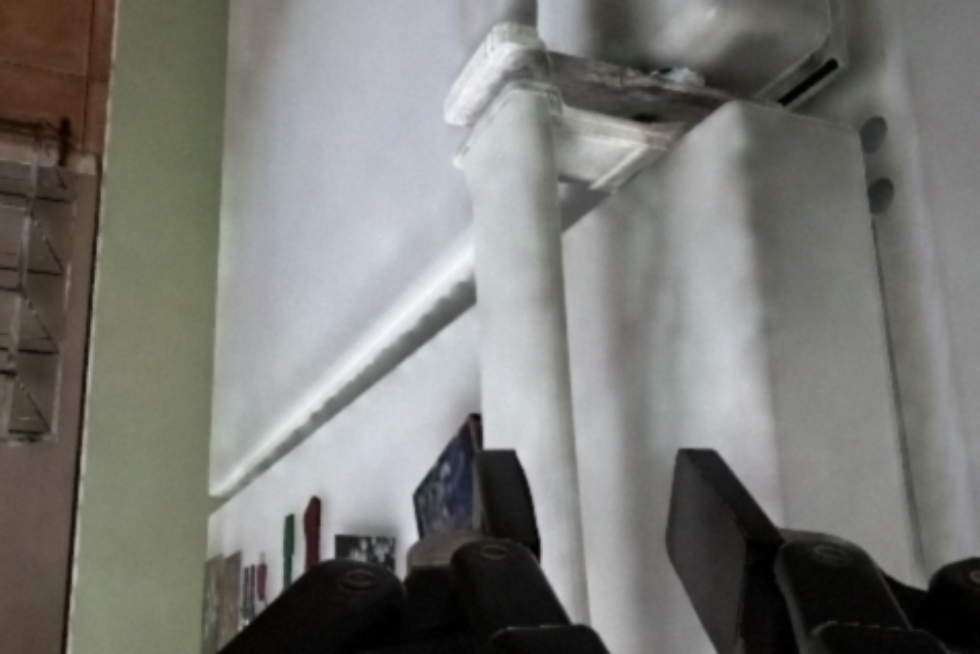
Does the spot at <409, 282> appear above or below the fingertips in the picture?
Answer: In the picture, the spot at <409, 282> is above the fingertips.
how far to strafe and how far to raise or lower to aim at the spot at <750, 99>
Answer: Centering the claw on the spot at <750, 99> means moving it 5.3 centimetres right and 6.4 centimetres up.
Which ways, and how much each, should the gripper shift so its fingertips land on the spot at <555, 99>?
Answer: Your fingertips get to the spot at <555, 99> if you move the hand 0.1 centimetres left, 6.5 centimetres up and 6.8 centimetres forward.
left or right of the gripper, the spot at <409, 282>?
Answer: To grasp the spot at <409, 282>, the jaws have to slide left.
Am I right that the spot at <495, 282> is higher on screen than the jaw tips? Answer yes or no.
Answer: Yes.
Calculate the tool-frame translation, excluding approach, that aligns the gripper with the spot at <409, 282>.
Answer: In the gripper frame, pointing the fingers straight at the spot at <409, 282> calls for a shift of 3.2 centimetres left and 1.3 centimetres down.
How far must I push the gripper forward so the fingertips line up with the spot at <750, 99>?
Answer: Only counting the approach direction, the spot at <750, 99> is forward of the fingertip plane by 9.7 centimetres.
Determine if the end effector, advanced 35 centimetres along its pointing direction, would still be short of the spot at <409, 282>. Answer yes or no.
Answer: no
